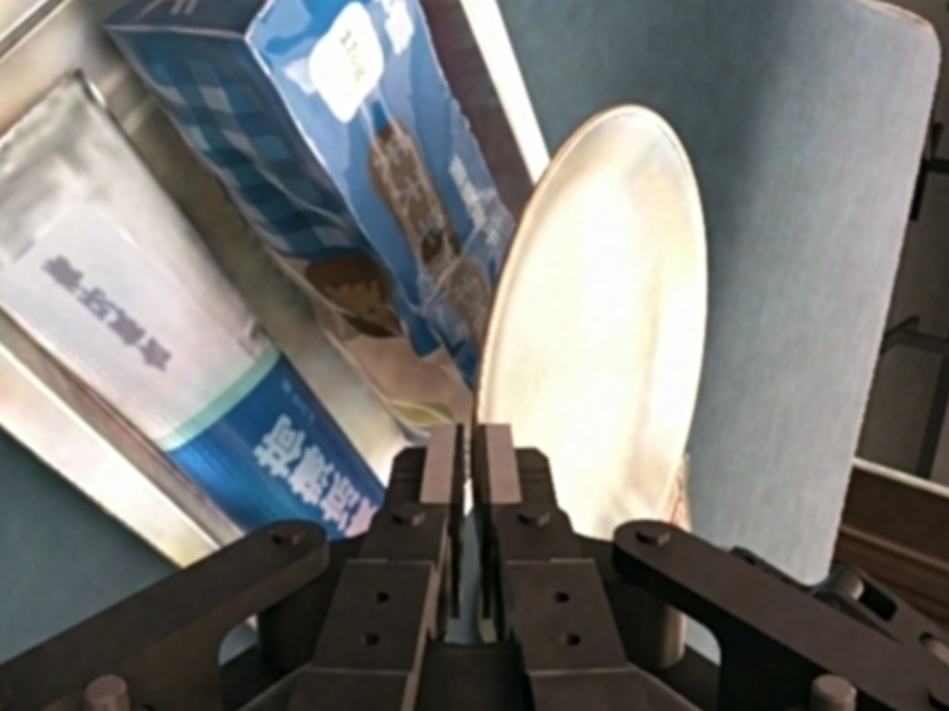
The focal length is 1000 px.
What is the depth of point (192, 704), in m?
0.14
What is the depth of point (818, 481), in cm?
86.7
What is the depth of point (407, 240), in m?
0.25
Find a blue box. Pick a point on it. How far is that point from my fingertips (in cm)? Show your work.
Where the fingertips would meet: pixel (471, 482), depth: about 19.8 cm
Blue box: pixel (347, 188), depth: about 22.3 cm
Forward = object depth - fingertip depth = 22.3 - 19.8 = 2.5 cm
Right of the fingertips: about -2.8 cm
Down from the fingertips: about -6.0 cm
Distance = sqrt(forward^2 + right^2 + down^2) = sqrt(2.5^2 + (-2.8)^2 + (-6.0)^2) = 7.1 cm
